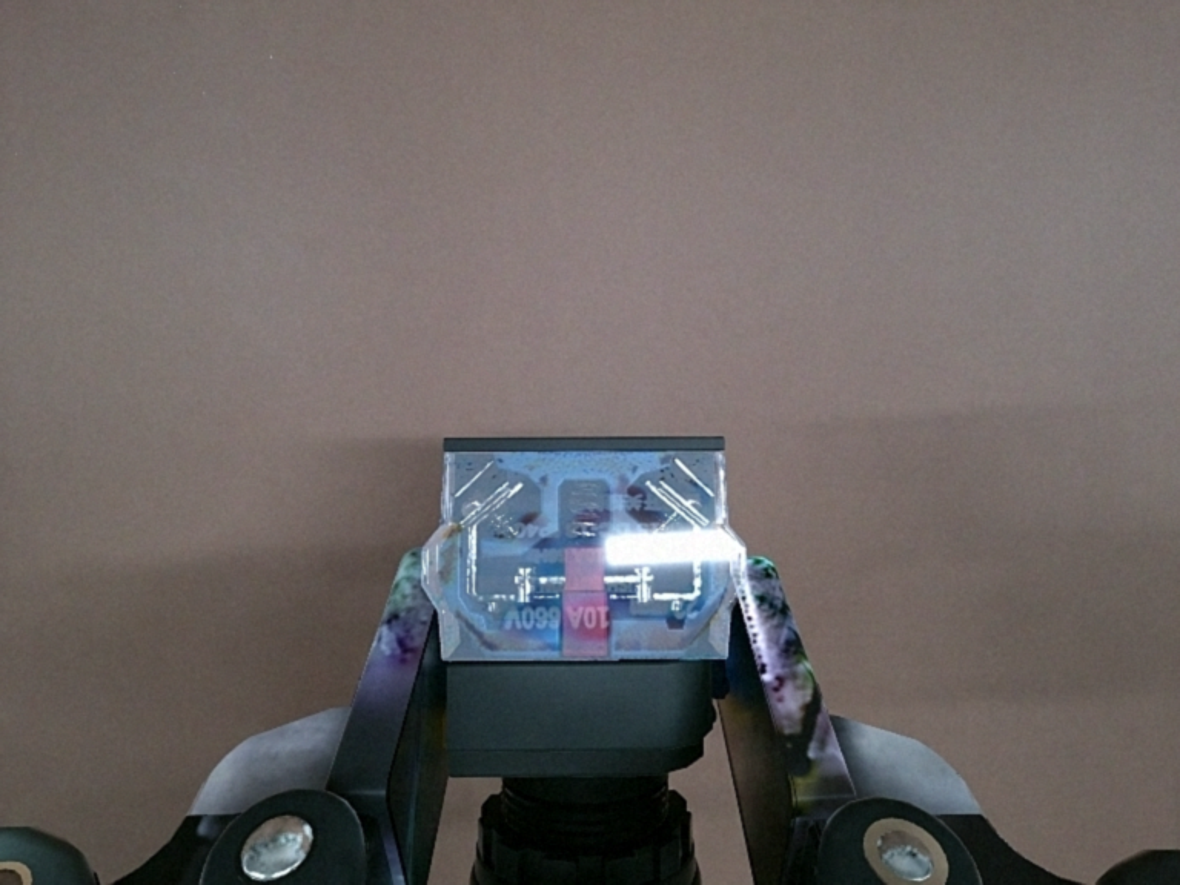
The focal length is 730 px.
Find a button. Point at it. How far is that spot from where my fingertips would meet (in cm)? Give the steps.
Where the fingertips would meet: pixel (583, 597), depth ~ 10.3 cm
Button: pixel (612, 646), depth ~ 8.2 cm
Forward = object depth - fingertip depth = 8.2 - 10.3 = -2.1 cm
Right of the fingertips ~ 0.3 cm
Down from the fingertips ~ 0.1 cm
Total distance = sqrt(forward**2 + right**2 + down**2) = sqrt((-2.1)**2 + 0.3**2 + 0.1**2) = 2.1 cm
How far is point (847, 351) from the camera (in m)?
0.196
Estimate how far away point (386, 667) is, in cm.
7.7
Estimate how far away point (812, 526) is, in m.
0.204
